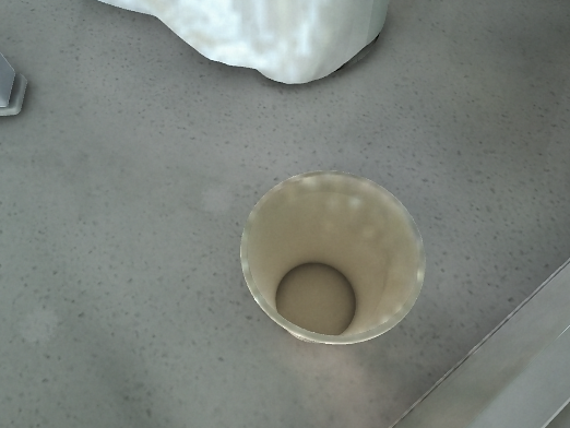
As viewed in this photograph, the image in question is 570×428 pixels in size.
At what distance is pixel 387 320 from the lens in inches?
7.44

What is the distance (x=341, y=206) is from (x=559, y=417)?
0.142m

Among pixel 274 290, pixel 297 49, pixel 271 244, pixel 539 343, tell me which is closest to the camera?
pixel 539 343

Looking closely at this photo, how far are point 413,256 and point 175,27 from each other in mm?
272

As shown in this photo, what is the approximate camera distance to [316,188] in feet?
0.750

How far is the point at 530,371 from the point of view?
18.8 cm

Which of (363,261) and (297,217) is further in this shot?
(363,261)

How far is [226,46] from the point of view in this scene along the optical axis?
342 millimetres

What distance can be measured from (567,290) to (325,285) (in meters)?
0.147

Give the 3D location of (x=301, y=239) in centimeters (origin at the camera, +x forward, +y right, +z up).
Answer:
(27.6, 1.1, -1.7)

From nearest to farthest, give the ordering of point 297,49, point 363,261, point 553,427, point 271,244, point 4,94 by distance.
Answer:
point 553,427 < point 271,244 < point 363,261 < point 297,49 < point 4,94

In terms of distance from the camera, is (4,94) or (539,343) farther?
(4,94)

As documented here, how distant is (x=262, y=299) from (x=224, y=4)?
0.228 m

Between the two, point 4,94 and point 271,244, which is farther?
point 4,94

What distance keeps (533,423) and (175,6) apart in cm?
34.4

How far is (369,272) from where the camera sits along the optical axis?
0.266m

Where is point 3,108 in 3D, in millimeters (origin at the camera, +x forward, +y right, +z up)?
(363, -245, 91)

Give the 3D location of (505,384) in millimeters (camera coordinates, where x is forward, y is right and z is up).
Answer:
(190, 100, -78)

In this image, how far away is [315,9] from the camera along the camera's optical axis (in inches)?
12.23

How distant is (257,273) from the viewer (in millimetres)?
223

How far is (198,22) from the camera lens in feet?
1.083

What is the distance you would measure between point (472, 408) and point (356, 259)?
110 mm

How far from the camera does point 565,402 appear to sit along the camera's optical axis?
0.601 feet
